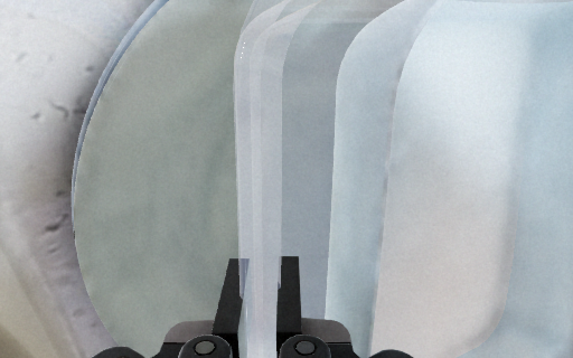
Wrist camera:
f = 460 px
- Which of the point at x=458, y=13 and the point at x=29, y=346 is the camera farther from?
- The point at x=29, y=346 is deeper.
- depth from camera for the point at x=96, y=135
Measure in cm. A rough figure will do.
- The depth is 17 centimeters.
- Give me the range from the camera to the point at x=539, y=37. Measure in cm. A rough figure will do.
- Maybe 20 centimeters.
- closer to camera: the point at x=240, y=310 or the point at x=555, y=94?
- The point at x=240, y=310 is nearer the lens.
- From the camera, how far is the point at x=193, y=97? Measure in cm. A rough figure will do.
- Approximately 19 centimeters.
